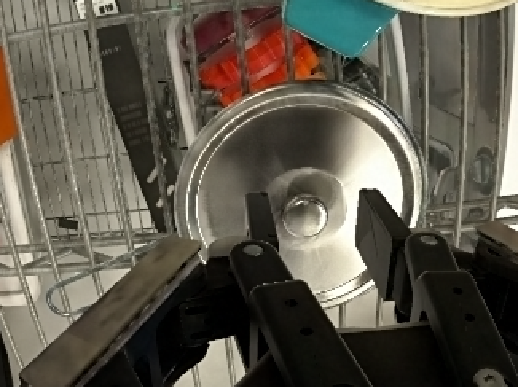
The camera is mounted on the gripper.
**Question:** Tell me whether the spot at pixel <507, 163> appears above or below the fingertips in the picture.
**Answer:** above

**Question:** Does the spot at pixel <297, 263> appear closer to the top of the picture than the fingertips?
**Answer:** no

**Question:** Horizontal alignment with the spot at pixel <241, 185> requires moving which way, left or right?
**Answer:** left

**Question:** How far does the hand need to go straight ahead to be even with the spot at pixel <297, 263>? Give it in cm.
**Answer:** about 1.8 cm

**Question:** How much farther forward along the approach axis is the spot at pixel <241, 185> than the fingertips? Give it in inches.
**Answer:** about 0.7 in

